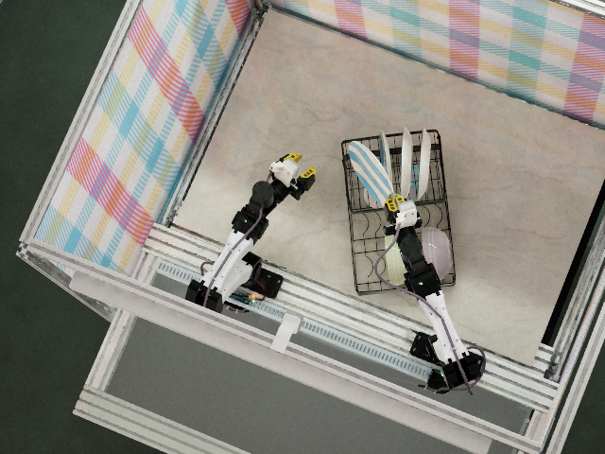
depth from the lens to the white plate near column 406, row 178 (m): 4.27
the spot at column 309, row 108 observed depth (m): 4.72
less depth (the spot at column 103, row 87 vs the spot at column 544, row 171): spot at column 103, row 87
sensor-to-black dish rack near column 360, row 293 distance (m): 4.53
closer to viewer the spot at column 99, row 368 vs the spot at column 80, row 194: spot at column 80, row 194
